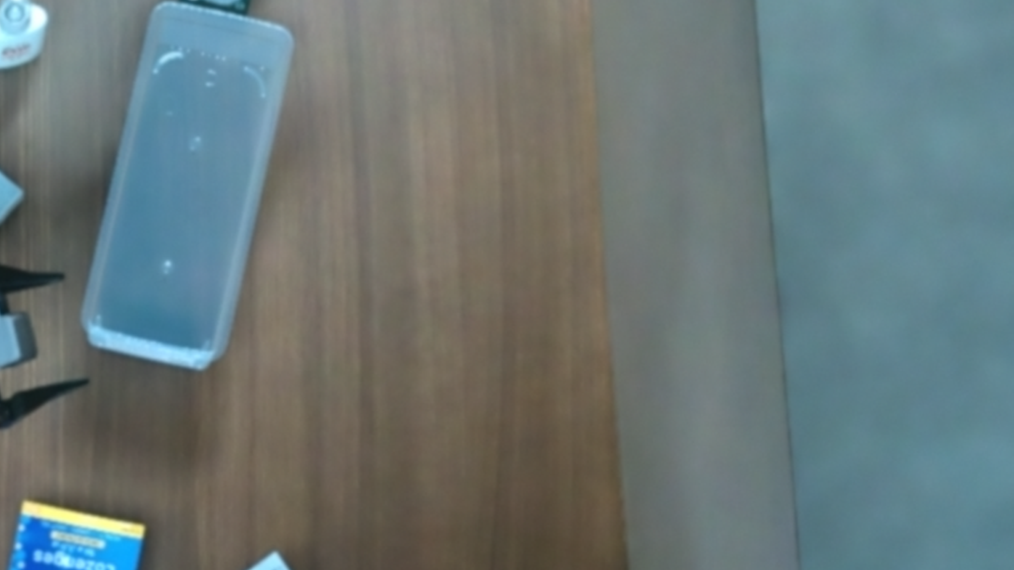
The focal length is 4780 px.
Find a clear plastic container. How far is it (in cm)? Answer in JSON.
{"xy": [178, 254], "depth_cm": 432.6}
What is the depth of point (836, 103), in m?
5.22
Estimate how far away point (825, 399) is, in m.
5.13
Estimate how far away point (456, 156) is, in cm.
438.6
